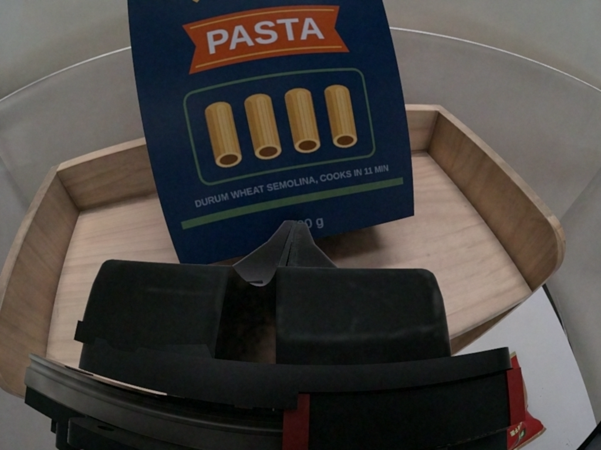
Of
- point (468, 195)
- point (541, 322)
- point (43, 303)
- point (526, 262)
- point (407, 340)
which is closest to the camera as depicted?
point (407, 340)

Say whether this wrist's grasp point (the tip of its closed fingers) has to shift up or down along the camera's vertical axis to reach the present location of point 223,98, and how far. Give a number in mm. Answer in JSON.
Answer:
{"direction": "up", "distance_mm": 59}

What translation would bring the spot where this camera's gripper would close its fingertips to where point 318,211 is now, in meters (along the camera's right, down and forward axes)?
(0.014, -0.005, 0.010)

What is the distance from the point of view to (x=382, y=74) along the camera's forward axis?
13.8 cm

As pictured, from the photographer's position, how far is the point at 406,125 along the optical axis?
0.150 m

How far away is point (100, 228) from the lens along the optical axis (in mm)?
212

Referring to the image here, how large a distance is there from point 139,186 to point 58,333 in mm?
146

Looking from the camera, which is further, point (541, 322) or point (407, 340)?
point (541, 322)

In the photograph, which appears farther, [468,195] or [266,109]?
[468,195]

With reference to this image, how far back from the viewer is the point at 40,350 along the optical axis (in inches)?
5.04

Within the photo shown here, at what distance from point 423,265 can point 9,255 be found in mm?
304

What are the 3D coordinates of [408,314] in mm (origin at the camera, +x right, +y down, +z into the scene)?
(13, 11, 31)

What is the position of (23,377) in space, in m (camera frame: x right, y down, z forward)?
(-0.178, 0.098, 0.101)

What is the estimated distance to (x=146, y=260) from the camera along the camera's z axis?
19.1 cm

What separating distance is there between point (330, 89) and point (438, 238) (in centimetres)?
14.3

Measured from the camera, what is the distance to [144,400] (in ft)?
0.099

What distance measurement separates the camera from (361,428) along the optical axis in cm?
2.5

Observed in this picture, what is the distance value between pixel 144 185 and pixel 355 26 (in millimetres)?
213

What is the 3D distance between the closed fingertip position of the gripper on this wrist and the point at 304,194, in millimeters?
15

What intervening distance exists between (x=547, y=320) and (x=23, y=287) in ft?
3.331

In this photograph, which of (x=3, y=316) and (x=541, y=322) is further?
(x=541, y=322)

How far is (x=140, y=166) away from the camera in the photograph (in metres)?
0.216

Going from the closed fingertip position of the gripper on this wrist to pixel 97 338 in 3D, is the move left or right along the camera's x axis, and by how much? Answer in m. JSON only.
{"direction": "left", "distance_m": 0.023}

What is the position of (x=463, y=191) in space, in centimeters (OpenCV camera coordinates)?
(15.7, -3.2, 24.1)

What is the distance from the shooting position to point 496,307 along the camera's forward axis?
16.5cm

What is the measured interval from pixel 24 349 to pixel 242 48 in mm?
229

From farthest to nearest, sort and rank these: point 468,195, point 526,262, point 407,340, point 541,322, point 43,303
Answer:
1. point 541,322
2. point 468,195
3. point 526,262
4. point 43,303
5. point 407,340
